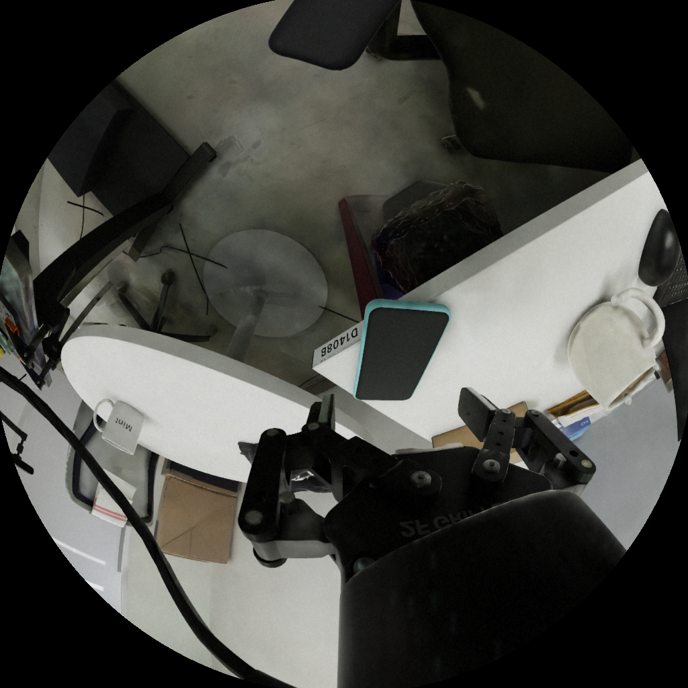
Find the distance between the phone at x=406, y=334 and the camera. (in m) Roughly 0.197 m
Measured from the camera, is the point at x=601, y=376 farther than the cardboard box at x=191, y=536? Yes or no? No
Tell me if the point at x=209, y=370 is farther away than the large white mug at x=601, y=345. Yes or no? Yes
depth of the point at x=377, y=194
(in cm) Roughly 73.7 cm
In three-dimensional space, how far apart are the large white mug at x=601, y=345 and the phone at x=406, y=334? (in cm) Roughly 21.5 cm
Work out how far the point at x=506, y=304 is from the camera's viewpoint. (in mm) Roughly 181 mm
